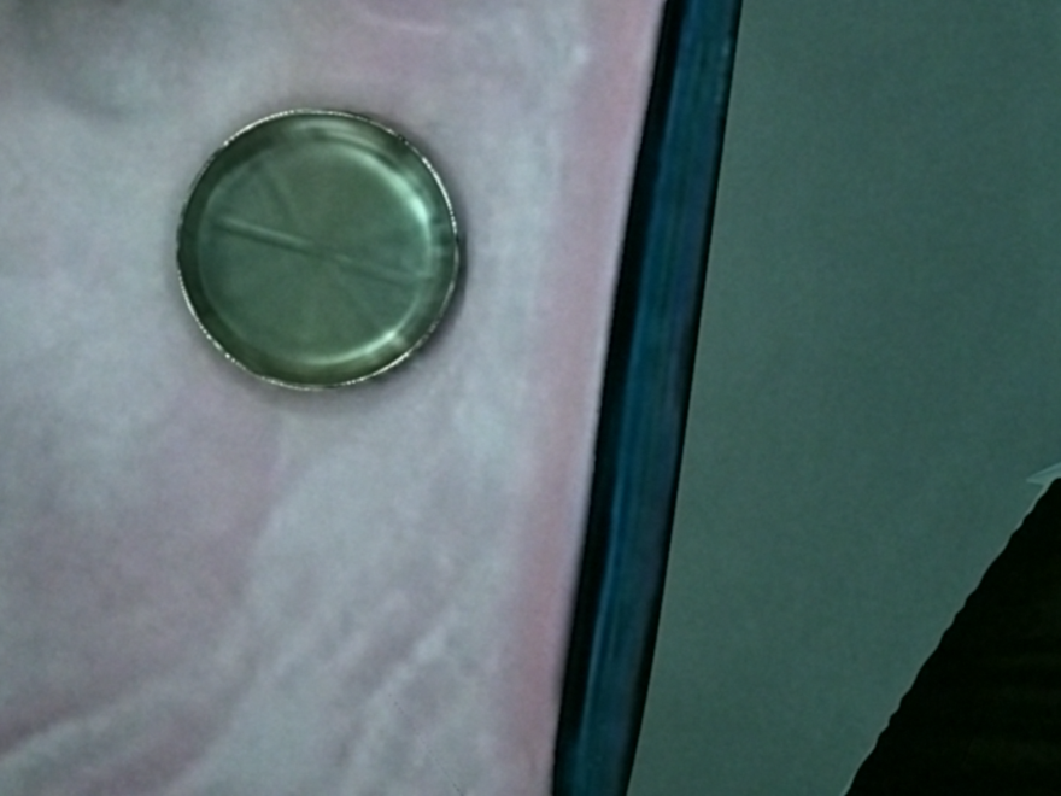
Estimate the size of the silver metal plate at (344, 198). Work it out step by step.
True size ≈ 14.0 cm
Edge pixels: (217, 349), (417, 148)
Apparent size = √((417 - 217)² + (349 - 148)²) = 284 px
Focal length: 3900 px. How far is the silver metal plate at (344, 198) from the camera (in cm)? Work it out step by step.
Depth = focal length · true size / apparent size = 3900 · 14.0 / 284 = 192.3 cm
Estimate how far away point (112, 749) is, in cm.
189.2
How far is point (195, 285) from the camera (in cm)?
191.6
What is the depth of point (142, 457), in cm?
191.1
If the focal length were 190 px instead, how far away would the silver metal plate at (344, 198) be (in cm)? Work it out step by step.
Depth = focal length · true size / apparent size = 190 · 14.0 / 284 = 9.4 cm
